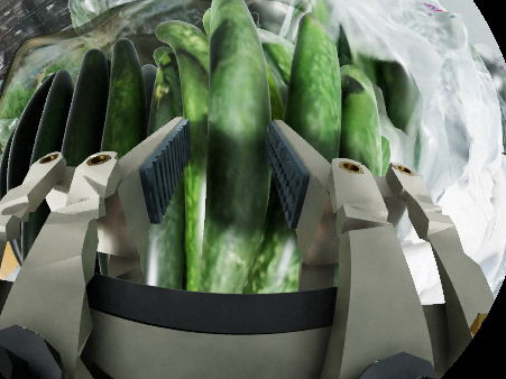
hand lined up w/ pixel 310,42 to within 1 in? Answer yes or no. No
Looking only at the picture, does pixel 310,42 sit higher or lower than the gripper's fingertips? Higher
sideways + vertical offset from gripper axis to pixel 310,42 Right: 5.6 cm / up: 5.8 cm
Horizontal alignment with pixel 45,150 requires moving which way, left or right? Left
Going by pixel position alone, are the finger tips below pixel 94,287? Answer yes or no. No
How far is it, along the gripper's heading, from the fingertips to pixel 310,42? 4.9 cm
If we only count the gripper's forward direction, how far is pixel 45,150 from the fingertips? 2.1 cm
